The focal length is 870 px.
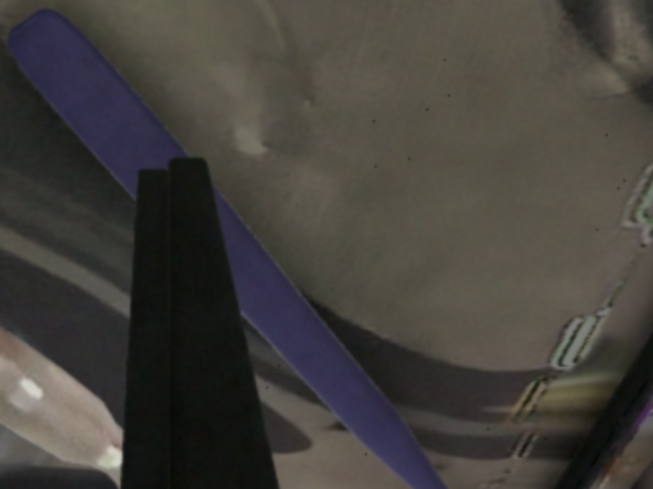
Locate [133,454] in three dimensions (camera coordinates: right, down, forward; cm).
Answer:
(-1.3, 1.4, 5.7)

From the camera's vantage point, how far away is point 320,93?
14.4cm

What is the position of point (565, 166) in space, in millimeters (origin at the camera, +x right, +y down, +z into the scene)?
(40, -15, 163)

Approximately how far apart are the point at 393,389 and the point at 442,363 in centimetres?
1.2

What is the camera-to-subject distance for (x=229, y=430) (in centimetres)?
5.9

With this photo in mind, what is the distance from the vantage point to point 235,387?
0.205ft

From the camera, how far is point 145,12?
0.422 feet

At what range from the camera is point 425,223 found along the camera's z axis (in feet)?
0.55

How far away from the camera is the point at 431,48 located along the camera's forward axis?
5.59 inches

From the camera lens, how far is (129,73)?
135 millimetres

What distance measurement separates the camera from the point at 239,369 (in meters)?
0.06

